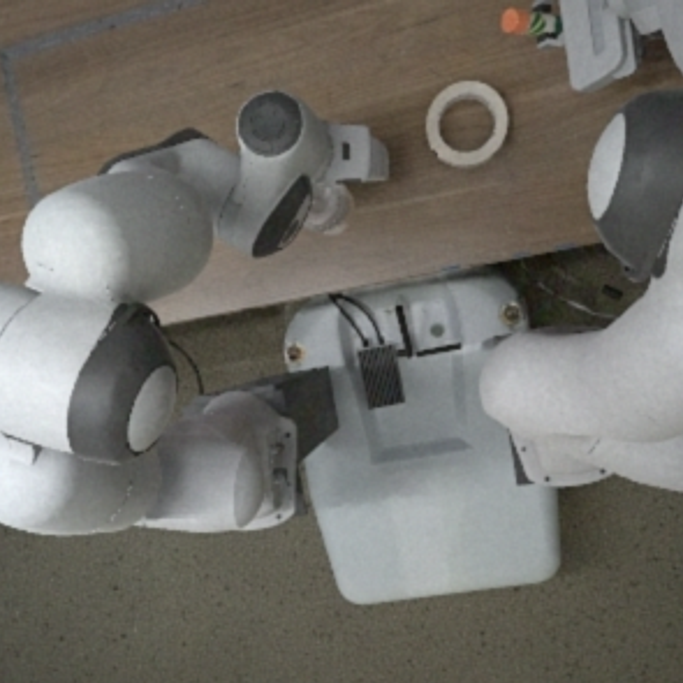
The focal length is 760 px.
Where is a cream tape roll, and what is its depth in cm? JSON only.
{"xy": [454, 96], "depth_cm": 106.5}
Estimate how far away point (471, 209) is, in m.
1.10
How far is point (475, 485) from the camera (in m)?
1.64
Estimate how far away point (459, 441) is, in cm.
165.7
